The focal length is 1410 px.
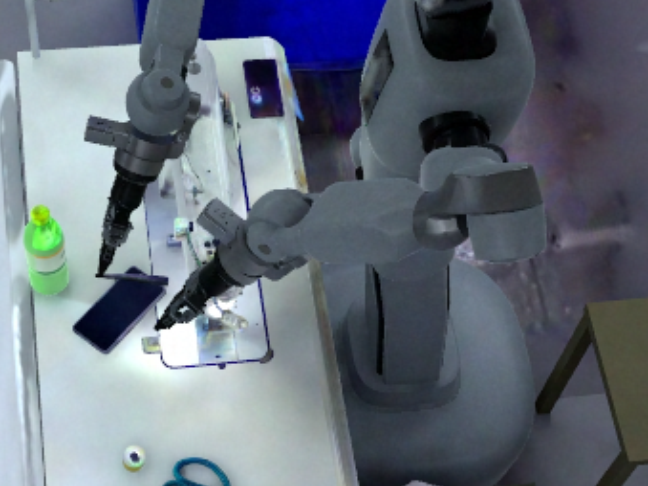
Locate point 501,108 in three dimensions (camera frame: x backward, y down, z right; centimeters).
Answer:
(-205.3, -19.3, 25.5)

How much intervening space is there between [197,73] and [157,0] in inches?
14.03

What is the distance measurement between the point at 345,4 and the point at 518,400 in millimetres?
1124

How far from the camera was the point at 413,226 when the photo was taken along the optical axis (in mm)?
1741

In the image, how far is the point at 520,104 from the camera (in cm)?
206.8

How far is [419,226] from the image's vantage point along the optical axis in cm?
173.4

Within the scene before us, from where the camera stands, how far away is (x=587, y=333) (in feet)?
9.638

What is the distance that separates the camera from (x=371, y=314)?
2818mm

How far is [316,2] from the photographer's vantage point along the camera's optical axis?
350.9 cm

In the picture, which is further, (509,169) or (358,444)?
(358,444)

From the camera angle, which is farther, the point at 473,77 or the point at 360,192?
the point at 473,77

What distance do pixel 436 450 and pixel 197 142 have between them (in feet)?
3.017

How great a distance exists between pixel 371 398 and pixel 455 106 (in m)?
1.025

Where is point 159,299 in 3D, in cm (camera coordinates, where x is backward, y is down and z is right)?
(-246.0, 9.8, -28.7)

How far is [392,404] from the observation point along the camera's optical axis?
2930 mm

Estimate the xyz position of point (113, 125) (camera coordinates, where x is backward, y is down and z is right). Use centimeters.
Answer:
(-207.7, -17.2, -30.8)

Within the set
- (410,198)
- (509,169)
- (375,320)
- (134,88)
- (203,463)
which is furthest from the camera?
(375,320)

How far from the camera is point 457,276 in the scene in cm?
313.8

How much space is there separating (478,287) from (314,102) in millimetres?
762

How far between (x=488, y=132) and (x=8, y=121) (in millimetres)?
1017

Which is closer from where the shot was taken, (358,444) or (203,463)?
(203,463)

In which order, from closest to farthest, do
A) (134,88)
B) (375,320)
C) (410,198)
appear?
(410,198), (134,88), (375,320)

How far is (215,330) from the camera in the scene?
244.9cm
